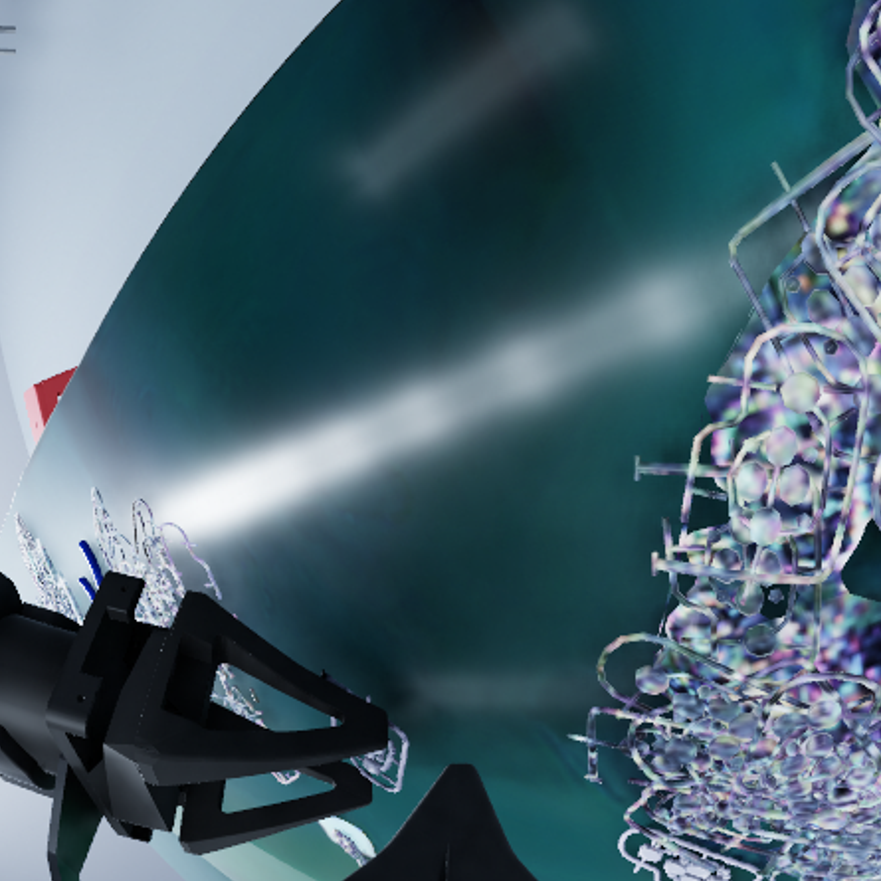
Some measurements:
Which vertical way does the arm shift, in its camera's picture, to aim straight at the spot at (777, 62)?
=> up
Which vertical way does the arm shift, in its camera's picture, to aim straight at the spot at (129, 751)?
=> down
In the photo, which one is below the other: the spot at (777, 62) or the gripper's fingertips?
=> the gripper's fingertips
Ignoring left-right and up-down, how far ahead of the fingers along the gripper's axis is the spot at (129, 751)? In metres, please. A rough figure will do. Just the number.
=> 0.03
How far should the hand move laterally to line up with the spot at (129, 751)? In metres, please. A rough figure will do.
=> 0.09 to the left
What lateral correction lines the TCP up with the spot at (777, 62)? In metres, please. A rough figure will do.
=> 0.06 to the right
